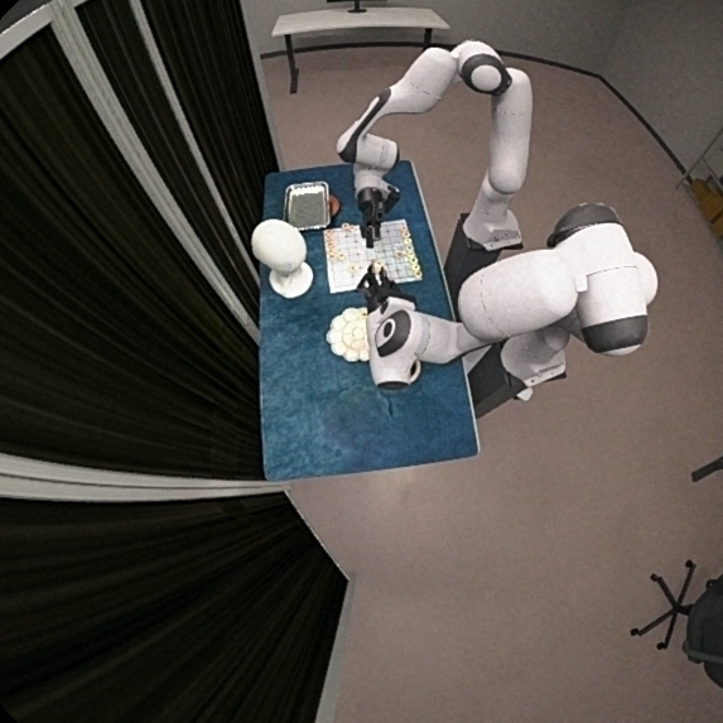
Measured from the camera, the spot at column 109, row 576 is 12.0 in away.
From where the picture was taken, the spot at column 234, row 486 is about 36.4 in away.
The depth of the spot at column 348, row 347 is 40.5 in.
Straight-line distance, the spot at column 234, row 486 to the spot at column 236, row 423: 7.6 in.
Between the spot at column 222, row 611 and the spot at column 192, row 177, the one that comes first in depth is the spot at column 222, row 611.
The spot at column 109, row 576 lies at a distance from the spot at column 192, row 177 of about 37.4 in.
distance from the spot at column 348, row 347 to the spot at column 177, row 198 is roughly 24.6 in
